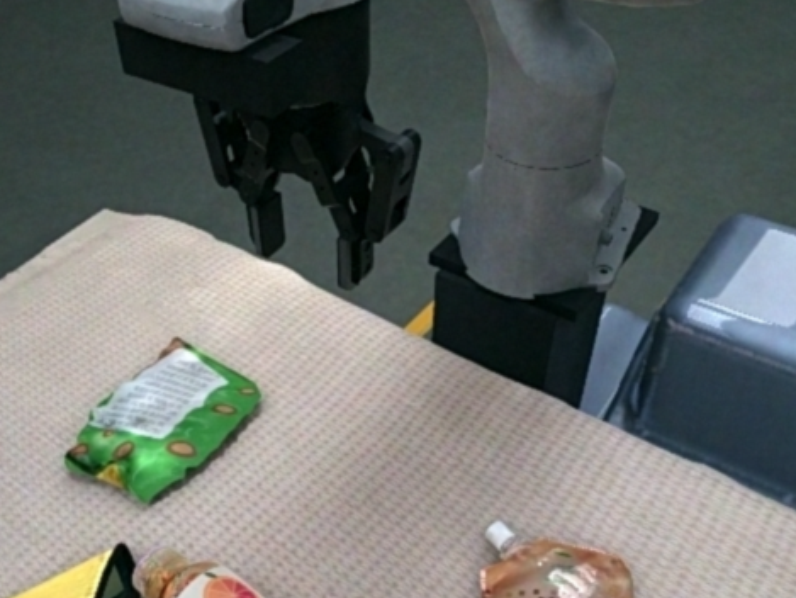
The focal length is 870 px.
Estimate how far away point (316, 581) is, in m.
0.67
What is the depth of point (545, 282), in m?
0.87
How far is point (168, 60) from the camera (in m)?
0.39
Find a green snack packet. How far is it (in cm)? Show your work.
Pixel: (145, 413)
Edge pixels: (98, 477), (226, 367)
Apparent span = √((226 - 98)² + (477 - 367)²) = 169 px
True span ≈ 15.5 cm
Depth = focal length × true span / apparent span = 870 × 15.5 / 169 = 79.8 cm
